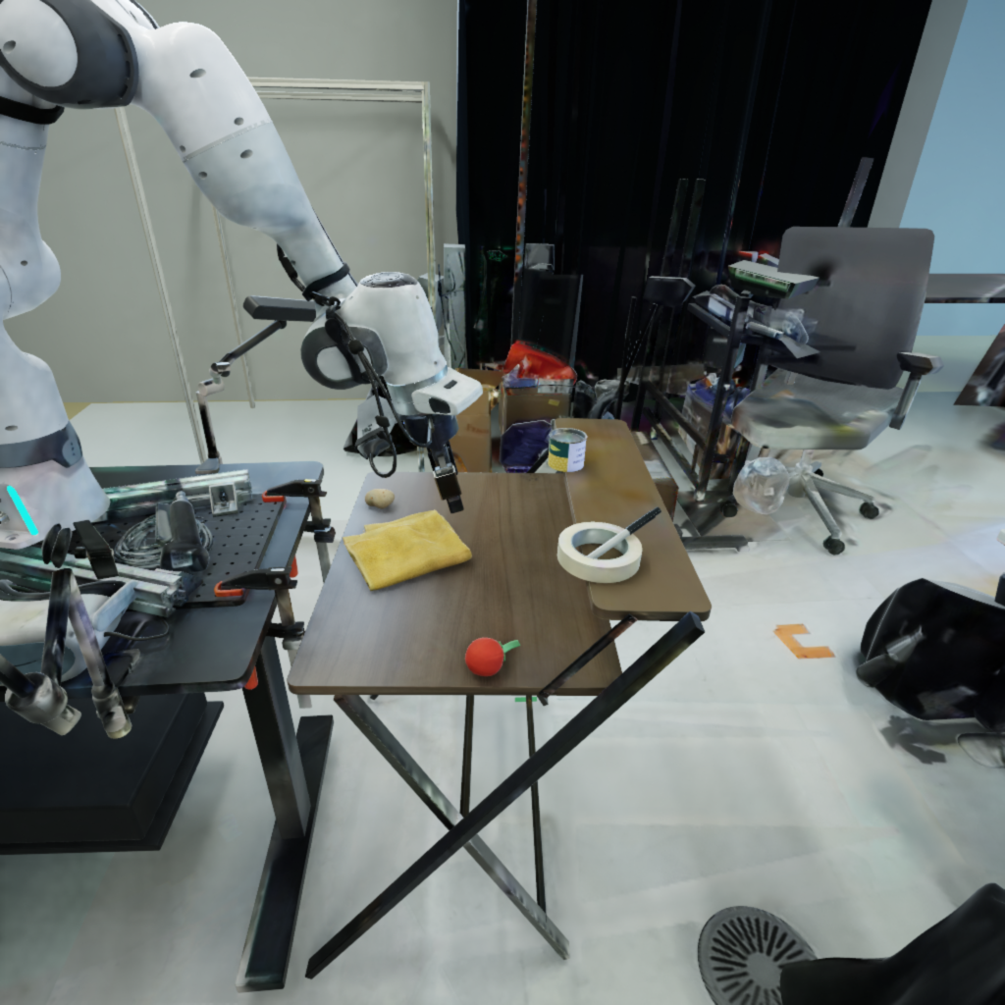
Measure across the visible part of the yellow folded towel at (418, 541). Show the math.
Physical size ≈ 18.1 cm
Edge pixels: (354, 563), (454, 530)
Size in the image = √((454 - 354)² + (563 - 530)²) = 105 px
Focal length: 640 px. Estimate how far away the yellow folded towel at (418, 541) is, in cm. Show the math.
Depth = focal length · physical size / size in the image = 640 · 18.1 / 105 = 110.3 cm
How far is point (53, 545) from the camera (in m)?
0.626
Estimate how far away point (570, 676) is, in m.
0.816
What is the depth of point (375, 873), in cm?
132.3
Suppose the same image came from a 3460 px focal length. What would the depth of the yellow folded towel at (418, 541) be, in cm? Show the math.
Depth = focal length · physical size / size in the image = 3460 · 18.1 / 105 = 596.4 cm
